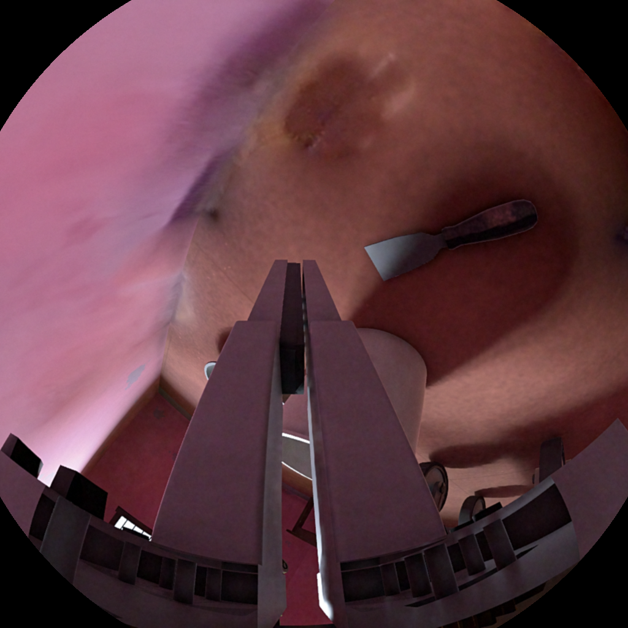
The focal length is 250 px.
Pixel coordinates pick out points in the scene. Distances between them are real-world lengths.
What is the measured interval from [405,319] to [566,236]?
0.232 meters

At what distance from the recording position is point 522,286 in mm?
212

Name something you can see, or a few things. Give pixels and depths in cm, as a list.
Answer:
- scraper [405,250]: 25.6 cm

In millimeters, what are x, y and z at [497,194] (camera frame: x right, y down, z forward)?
(176, -115, 175)

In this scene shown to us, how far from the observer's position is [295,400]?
286 mm

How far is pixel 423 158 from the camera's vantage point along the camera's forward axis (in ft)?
0.628

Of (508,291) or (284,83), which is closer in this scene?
(284,83)

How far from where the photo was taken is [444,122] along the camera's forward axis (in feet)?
0.522

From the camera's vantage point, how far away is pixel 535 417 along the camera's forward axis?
0.298m

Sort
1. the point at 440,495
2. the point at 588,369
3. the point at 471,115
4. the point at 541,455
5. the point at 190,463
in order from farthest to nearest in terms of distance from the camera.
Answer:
the point at 440,495 → the point at 541,455 → the point at 588,369 → the point at 471,115 → the point at 190,463

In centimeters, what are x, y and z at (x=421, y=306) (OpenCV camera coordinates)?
(13.4, -0.9, 29.5)

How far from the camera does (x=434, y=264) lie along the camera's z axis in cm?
25.4

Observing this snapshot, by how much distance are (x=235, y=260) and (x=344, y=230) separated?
20.1 centimetres

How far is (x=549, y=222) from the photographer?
0.159 m

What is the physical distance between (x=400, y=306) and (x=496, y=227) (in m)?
0.159

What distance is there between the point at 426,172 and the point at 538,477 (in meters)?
0.547

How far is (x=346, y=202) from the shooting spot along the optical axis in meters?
0.257

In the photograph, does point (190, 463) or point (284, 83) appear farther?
point (284, 83)
